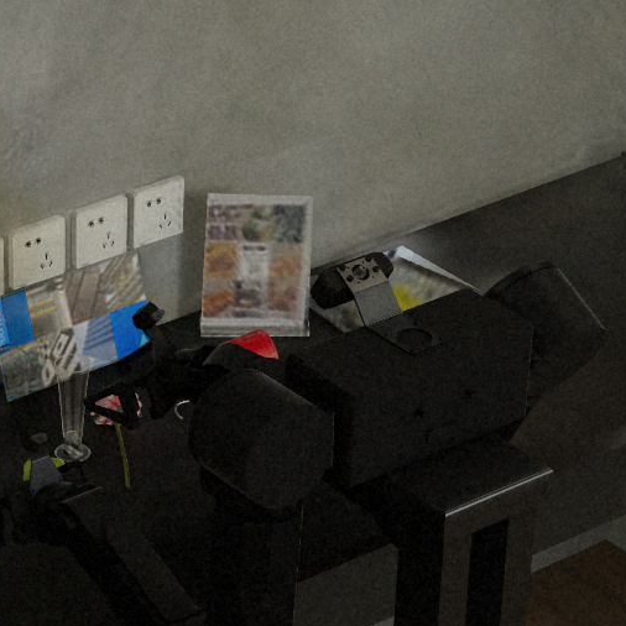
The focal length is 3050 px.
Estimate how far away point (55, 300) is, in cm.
417.0
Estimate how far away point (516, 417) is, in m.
3.39
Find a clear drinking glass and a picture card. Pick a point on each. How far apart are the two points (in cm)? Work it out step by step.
Clear drinking glass: at (71, 405), depth ≈ 397.7 cm
Picture card: at (238, 287), depth ≈ 426.6 cm
Offset in the image plane ≈ 28.6 cm
Depth offset = 426.6 − 397.7 = 28.9 cm
Distance = √(offset in the image plane² + depth offset²) = √(28.6² + 28.9²) = 40.7 cm
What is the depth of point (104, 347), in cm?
422.5
